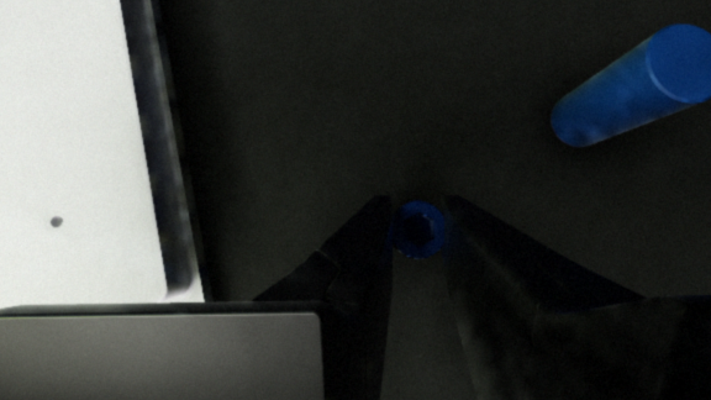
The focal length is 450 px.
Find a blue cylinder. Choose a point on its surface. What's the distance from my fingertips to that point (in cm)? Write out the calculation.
Where the fingertips would meet: at (410, 217), depth ~ 10.9 cm
Blue cylinder: at (688, 53), depth ~ 8.7 cm
Ahead = object depth - fingertip depth = 8.7 - 10.9 = -2.2 cm
Right of the fingertips ~ 5.2 cm
Down from the fingertips ~ -3.5 cm
Total distance = sqrt(ahead**2 + right**2 + down**2) = sqrt((-2.2)**2 + 5.2**2 + (-3.5)**2) = 6.6 cm
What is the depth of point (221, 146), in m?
0.130
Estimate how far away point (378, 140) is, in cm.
13.2
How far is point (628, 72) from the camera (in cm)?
9.3
